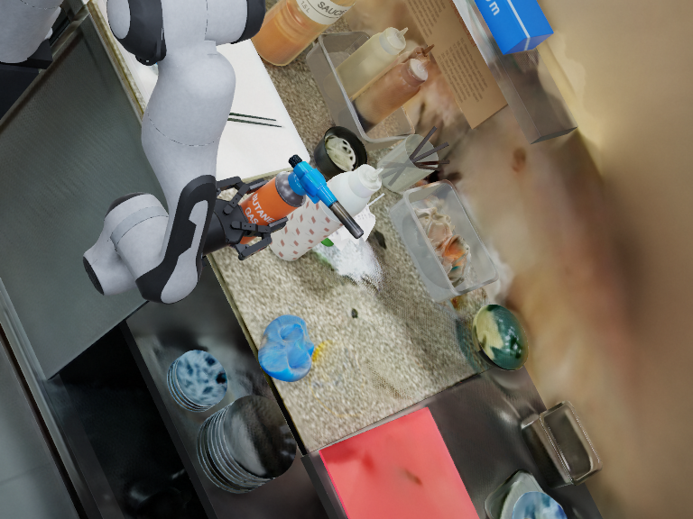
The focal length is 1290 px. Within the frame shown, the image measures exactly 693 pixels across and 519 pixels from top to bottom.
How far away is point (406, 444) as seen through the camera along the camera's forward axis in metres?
2.32

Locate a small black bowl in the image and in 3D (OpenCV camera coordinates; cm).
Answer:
(320, 159), at (-4.9, -19.1, 247.1)

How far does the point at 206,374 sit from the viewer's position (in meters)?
2.60

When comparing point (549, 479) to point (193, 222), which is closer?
point (193, 222)

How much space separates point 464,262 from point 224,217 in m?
0.63

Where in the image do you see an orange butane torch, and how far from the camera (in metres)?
(294, 185), 2.101 metres

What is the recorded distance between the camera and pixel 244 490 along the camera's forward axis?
2541mm

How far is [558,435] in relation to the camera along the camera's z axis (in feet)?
8.42

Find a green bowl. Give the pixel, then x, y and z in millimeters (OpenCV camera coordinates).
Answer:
(512,344), at (332, 171, 2587)

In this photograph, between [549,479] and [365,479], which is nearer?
[365,479]

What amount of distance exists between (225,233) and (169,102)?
0.41 m

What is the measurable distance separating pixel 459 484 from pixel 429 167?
62.3cm

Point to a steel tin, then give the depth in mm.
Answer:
[567, 438], 2555 mm

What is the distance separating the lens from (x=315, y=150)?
248.9 cm

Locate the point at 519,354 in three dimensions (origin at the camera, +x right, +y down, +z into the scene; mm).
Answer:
(344, 189, 2570)

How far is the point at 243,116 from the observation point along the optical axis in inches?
94.35

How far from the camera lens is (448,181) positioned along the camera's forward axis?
2604 millimetres

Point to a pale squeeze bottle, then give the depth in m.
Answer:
[367,61], 2.492 m

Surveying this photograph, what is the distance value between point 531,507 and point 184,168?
1.04 meters

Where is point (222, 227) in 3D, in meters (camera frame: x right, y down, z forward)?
(-0.200, -0.052, 2.084)

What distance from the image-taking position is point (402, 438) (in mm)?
2319
